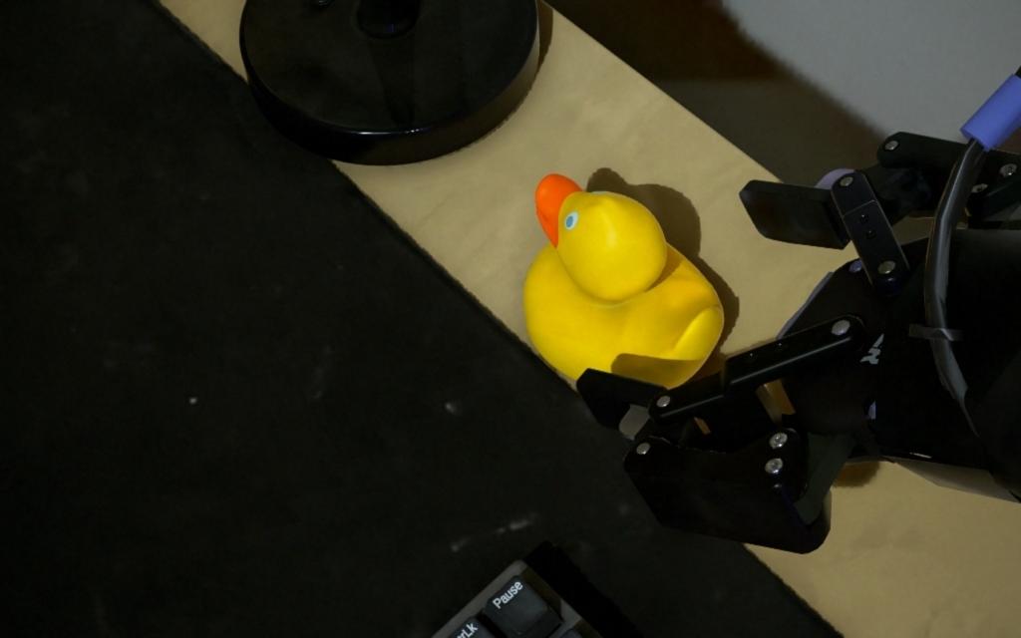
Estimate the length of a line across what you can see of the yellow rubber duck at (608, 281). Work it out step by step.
Real size: about 6.8 cm
Edges: (527, 272), (717, 295)
Size in pixels = sqrt((717 - 527)^2 + (295 - 272)^2) = 191 px
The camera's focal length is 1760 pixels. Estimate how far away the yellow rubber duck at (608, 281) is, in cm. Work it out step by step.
Depth = focal length * real size / size in pixels = 1760 * 6.8 / 191 = 62.7 cm
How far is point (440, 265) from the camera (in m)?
0.66
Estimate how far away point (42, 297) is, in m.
0.66
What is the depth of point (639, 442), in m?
0.52
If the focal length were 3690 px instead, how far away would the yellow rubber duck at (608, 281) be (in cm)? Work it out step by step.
Depth = focal length * real size / size in pixels = 3690 * 6.8 / 191 = 131.4 cm
